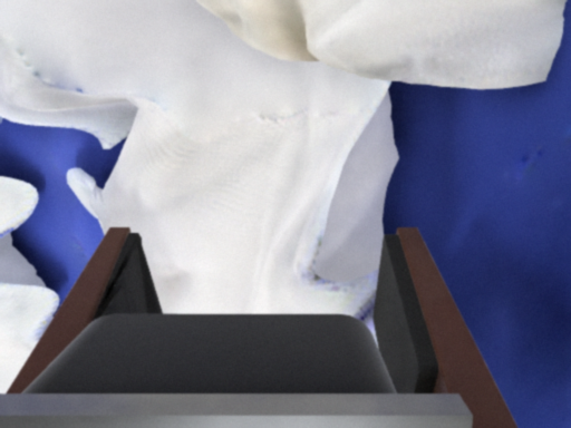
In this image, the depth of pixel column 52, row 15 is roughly 14.7 centimeters.
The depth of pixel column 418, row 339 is 8.4 centimeters.
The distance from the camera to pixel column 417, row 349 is 8.2 centimeters.
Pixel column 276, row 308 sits 13.6 centimeters from the camera.
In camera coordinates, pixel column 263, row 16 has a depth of 11.0 centimeters.
